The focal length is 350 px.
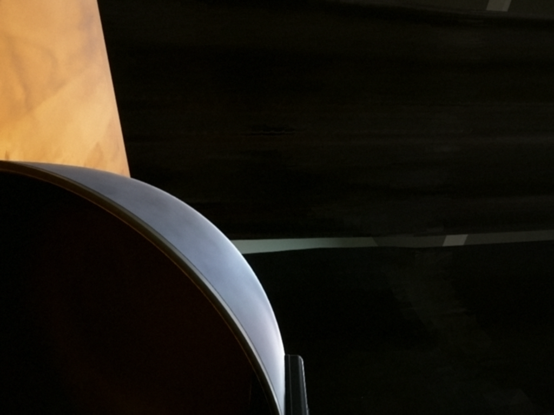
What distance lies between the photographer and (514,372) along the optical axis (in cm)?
59.9

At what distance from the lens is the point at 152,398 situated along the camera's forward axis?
0.187 m

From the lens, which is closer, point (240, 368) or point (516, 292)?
point (240, 368)

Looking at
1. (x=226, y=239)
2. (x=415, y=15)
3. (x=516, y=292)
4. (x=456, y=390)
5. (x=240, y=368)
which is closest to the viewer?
(x=226, y=239)

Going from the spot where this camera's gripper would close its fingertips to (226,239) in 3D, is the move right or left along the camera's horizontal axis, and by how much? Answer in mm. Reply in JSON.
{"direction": "left", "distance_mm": 18}

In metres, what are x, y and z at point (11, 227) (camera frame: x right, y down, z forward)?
(-0.119, 0.009, 0.158)

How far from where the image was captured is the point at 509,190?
0.781 metres

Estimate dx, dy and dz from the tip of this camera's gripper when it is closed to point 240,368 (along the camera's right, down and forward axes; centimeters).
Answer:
(-1.7, 1.4, 3.9)

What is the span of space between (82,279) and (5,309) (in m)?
0.039

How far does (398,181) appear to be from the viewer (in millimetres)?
740

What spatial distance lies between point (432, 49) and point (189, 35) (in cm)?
42.1

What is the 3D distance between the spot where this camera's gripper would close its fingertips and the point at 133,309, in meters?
0.092

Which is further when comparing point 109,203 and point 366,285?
point 366,285

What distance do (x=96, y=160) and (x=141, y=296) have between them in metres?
0.289

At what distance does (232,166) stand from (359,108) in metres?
0.263

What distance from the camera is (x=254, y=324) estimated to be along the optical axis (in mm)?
99

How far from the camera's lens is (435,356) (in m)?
0.620

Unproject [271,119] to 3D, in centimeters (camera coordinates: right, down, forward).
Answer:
(-1.0, -16.4, 65.7)

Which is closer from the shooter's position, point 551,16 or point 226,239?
point 226,239

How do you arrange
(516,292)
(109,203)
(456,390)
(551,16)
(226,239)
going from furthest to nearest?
1. (516,292)
2. (551,16)
3. (456,390)
4. (226,239)
5. (109,203)

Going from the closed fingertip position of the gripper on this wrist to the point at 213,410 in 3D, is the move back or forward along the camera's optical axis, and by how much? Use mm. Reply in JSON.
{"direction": "forward", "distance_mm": 47}

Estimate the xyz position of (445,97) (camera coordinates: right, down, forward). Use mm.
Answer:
(321, -210, 673)

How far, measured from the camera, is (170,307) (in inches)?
6.87

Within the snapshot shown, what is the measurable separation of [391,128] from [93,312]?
0.623m

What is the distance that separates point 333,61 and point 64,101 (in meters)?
0.441

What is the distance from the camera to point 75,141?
0.352m

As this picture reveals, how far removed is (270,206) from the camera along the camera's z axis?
2.326ft
